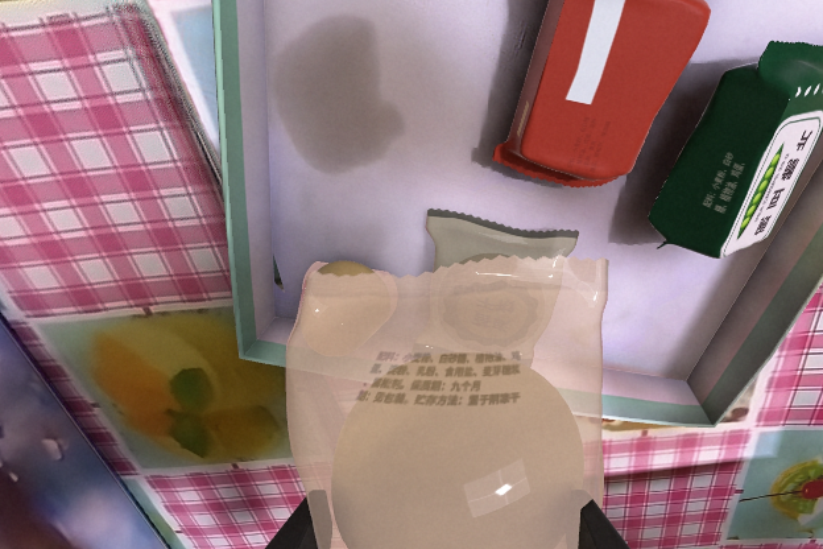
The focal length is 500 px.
Input: camera view, up or down, to get the fingers pointed at the green snack pack located at x=733, y=164
Output: up
Input: fingertips to the red snack pack located at x=603, y=89, forward component along the gripper's axis only, in cm? Leave out the unit.
Output: 10.3
Input: Give the horizontal offset in the image from the fingertips to the green snack pack located at x=733, y=164. In cm, please. Leave out the unit. Count right as positive.
Output: 9.6
Input: In the approach direction, what's the distance between the fingertips and the green snack pack located at x=733, y=164, in cm? Leave out the unit.
Output: 9.6
Input: The gripper needs to line up with the red snack pack located at x=603, y=89; what side-to-side move does that take, in cm? Leave out the unit. Count right as positive.
Output: 5.0
Input: What vertical correction in the tool frame aligns the tool tip with the red snack pack located at x=603, y=89, in cm? Leave out the unit. Use signs: + is up.
Output: 7.1
